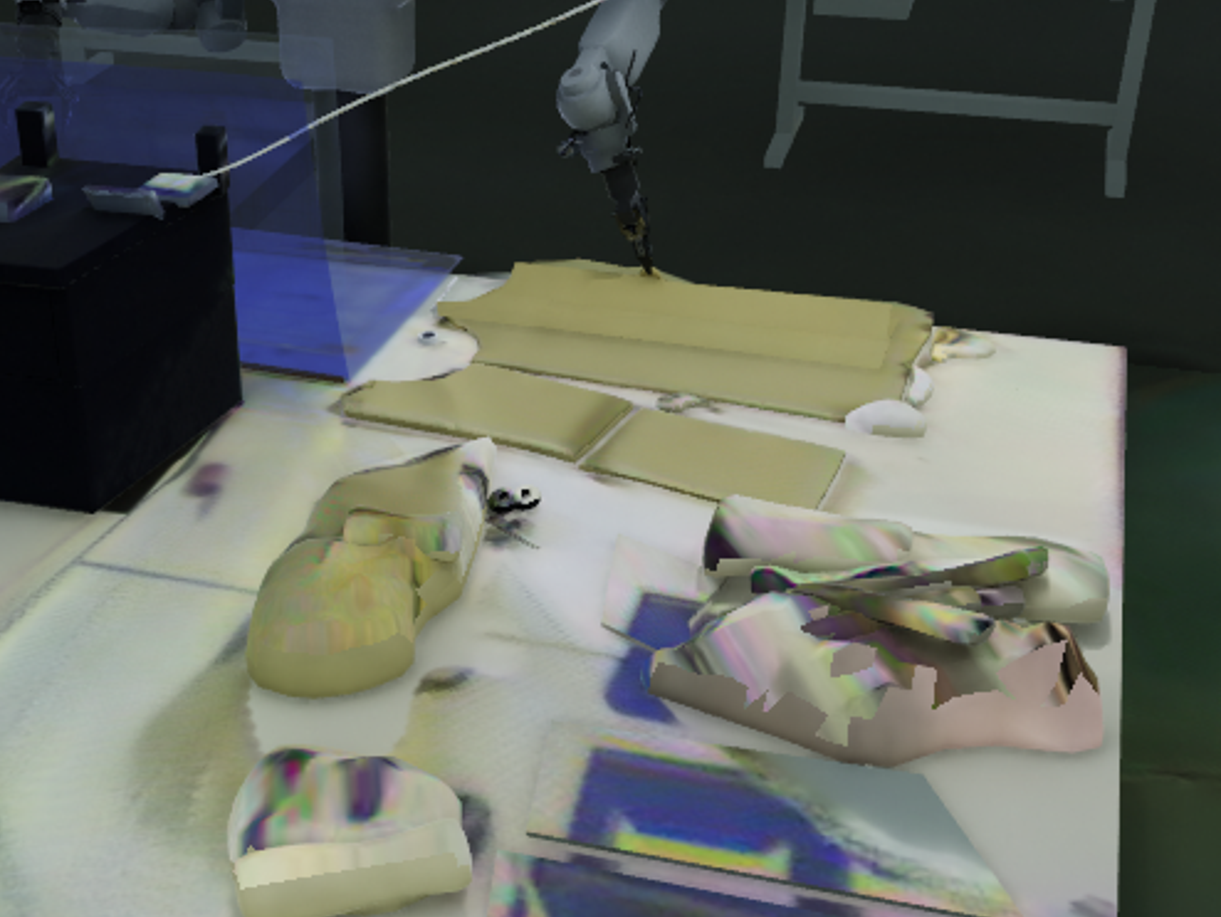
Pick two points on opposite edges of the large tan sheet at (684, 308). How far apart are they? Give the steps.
Actual size ≈ 60.9 cm
Opposite edges: (502, 286), (891, 333)
Size in pixels = sqrt((891 - 502)^2 + (333 - 286)^2) = 392 px
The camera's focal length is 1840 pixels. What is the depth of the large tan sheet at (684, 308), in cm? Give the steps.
Distance = focal length * actual size / size in pixels = 1840 * 60.9 / 392 = 285.9 cm
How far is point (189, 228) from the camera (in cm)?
244.7
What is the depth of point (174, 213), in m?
2.40
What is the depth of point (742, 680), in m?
1.98
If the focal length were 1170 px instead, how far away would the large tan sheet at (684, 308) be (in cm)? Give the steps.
Distance = focal length * actual size / size in pixels = 1170 * 60.9 / 392 = 181.8 cm
